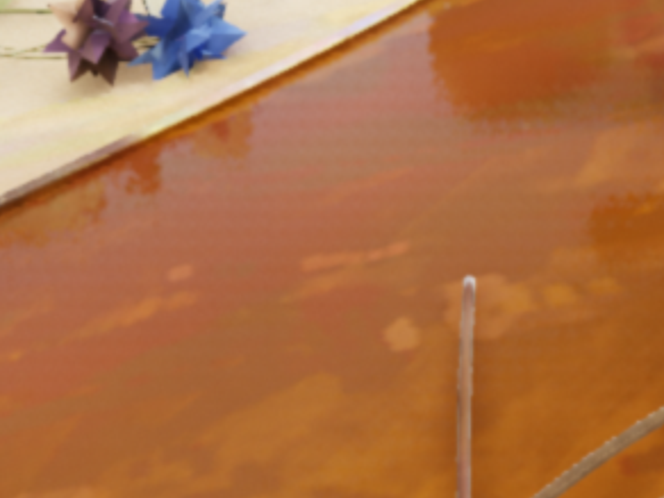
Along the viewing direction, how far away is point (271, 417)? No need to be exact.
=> about 39 centimetres
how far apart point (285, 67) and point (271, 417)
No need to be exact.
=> about 19 centimetres
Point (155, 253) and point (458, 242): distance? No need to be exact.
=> about 10 centimetres
